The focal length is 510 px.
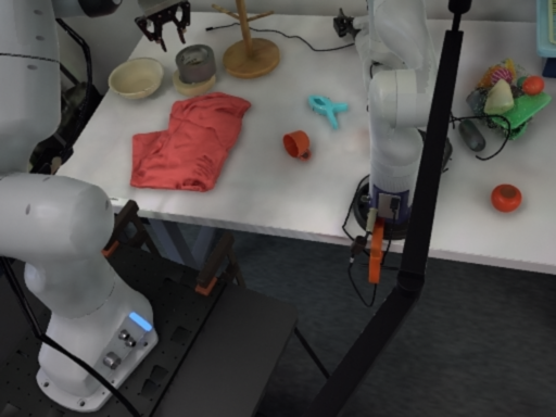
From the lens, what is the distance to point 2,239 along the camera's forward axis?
0.61 metres

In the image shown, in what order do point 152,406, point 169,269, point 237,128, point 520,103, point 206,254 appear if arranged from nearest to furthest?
point 152,406 → point 169,269 → point 520,103 → point 237,128 → point 206,254

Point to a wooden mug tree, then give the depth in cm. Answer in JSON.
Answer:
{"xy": [253, 62], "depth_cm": 138.8}

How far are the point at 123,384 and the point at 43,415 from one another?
135 millimetres

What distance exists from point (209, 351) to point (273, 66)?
2.666 feet

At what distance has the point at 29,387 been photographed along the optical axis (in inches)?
34.15

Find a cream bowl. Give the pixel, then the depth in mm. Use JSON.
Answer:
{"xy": [134, 84], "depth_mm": 1420}

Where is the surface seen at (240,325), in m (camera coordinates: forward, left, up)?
(0.903, 0.067, -0.208)

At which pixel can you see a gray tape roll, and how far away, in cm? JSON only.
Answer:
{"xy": [210, 64], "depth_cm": 132.7}

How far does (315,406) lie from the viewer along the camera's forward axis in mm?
368

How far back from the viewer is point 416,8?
2.850ft

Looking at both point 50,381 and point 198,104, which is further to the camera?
point 198,104

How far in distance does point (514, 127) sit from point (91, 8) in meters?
0.86

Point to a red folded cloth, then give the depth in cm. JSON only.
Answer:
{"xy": [194, 121], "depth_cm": 125.0}

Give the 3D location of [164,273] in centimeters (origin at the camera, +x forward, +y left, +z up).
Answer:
(97.5, 21.8, -12.4)

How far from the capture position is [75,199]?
0.60 metres

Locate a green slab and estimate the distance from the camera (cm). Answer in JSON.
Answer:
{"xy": [529, 103], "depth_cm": 110.4}

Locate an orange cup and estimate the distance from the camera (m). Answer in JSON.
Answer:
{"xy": [301, 146], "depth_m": 1.148}

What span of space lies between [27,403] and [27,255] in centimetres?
37.4

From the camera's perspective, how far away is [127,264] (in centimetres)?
99.7

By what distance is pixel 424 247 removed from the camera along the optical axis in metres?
0.41

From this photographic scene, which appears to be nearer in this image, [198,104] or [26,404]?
[26,404]

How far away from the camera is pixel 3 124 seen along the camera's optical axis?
1.925 feet
